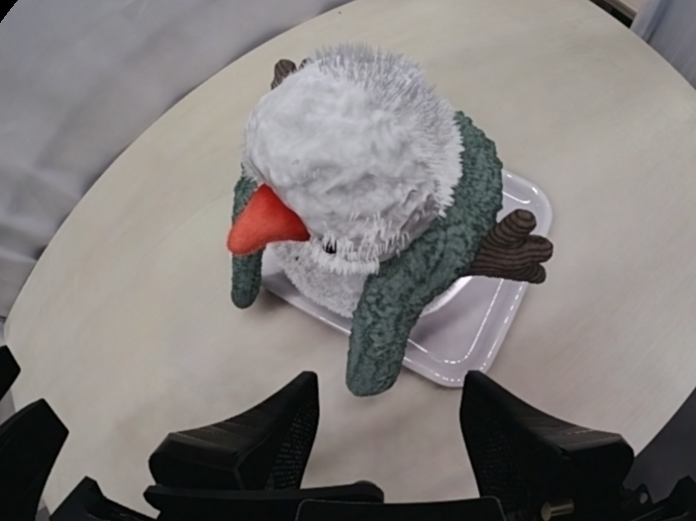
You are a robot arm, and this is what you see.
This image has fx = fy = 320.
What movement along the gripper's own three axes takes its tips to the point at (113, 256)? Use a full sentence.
The fingertips will meet the point at (113, 256) after a gripper-frame move of 36.8 cm left, 3.2 cm up and 21.7 cm forward.
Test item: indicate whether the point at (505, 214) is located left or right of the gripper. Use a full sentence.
In the photo, the point at (505, 214) is found to the right of the gripper.
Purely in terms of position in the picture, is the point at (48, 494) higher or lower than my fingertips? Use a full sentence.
The point at (48, 494) is lower in the picture.
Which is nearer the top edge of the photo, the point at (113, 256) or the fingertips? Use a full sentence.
The point at (113, 256) is closer to the top edge than the fingertips.
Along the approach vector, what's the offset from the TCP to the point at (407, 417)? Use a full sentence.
Along the tool axis, the point at (407, 417) sits beyond the tool tip by 11.0 cm.
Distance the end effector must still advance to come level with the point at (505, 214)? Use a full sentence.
To be level with the point at (505, 214), the gripper must still advance 17.2 cm.
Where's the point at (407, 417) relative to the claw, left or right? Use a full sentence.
Relative to my fingers, the point at (407, 417) is on my right.
